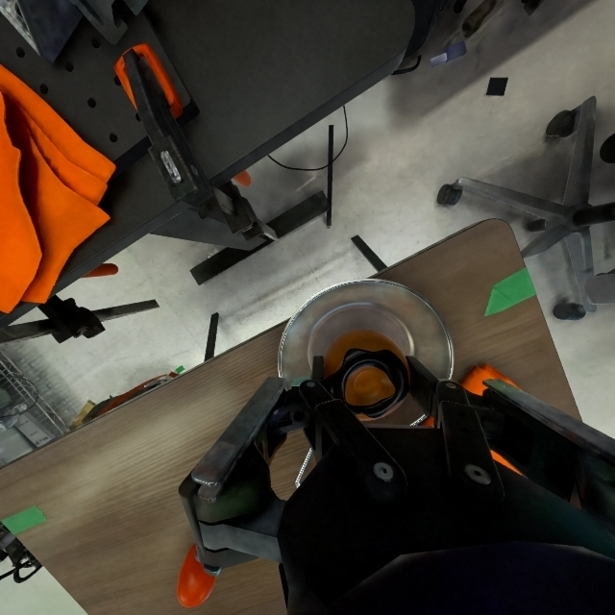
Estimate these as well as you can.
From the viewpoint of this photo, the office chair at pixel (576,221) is 61.3 centimeters away.
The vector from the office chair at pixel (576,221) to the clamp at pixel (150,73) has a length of 98.6 centimeters.
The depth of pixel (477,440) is 7.2 centimeters.
